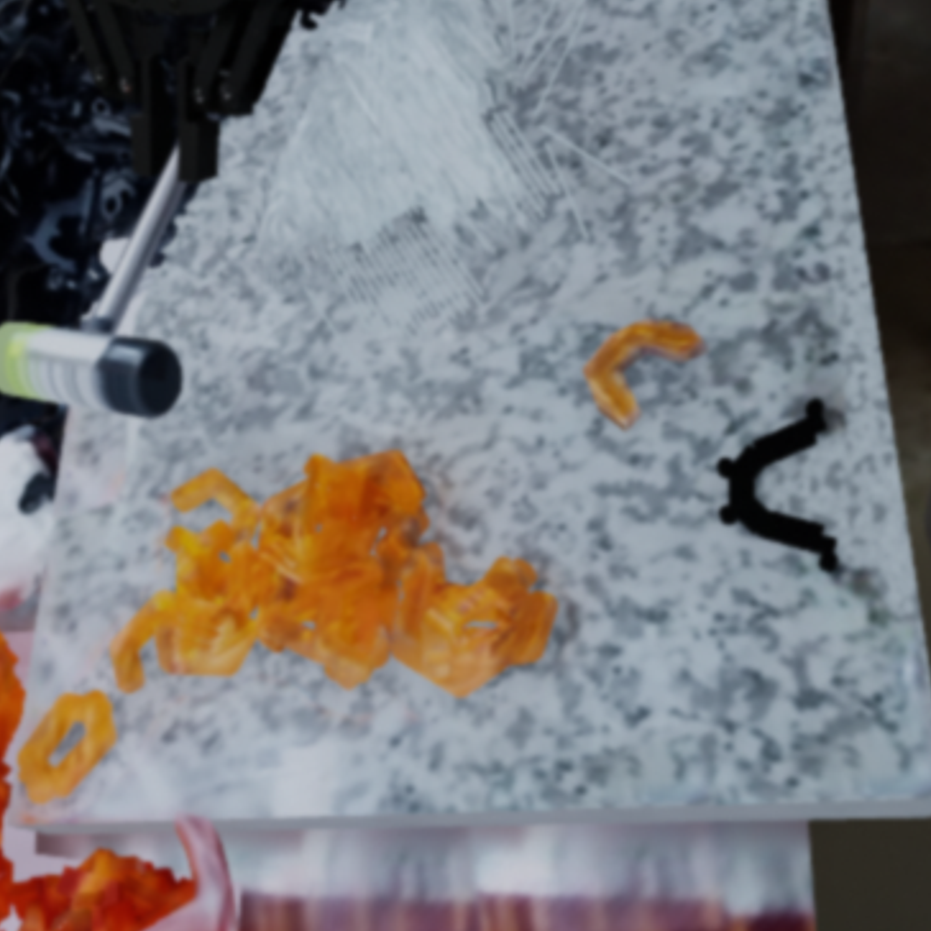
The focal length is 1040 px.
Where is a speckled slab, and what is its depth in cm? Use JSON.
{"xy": [732, 676], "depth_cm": 30.3}
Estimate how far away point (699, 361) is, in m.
0.343
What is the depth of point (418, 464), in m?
0.368
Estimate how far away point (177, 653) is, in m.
0.369
